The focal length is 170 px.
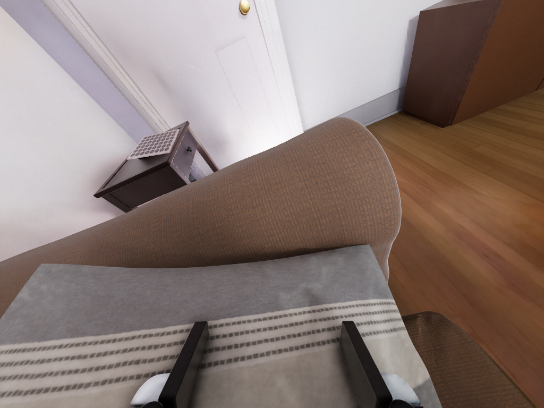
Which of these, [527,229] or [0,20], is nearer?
[527,229]

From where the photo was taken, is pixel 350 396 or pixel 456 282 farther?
pixel 456 282

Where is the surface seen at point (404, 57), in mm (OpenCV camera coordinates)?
(933, -1039, 1203)

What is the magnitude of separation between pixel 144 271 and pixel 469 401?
0.396 metres

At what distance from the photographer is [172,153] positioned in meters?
0.820

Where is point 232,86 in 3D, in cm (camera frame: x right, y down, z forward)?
(-26.0, -78.0, 113.3)

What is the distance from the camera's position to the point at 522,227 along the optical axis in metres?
0.671

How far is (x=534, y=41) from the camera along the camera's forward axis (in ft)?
2.741

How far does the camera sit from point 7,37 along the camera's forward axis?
73.6 centimetres

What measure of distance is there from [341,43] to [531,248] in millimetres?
1368

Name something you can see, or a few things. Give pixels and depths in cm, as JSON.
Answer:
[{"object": "dotted square sheet", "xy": [150, 144], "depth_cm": 94.0}]

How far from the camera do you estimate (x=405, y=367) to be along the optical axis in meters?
0.115

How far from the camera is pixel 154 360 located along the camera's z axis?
3.86 inches

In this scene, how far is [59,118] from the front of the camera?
0.808 metres

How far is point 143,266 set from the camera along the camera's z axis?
0.222 m

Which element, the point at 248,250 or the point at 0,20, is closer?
the point at 248,250

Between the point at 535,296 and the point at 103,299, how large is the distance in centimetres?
108.6

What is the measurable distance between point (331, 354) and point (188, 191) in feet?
0.805
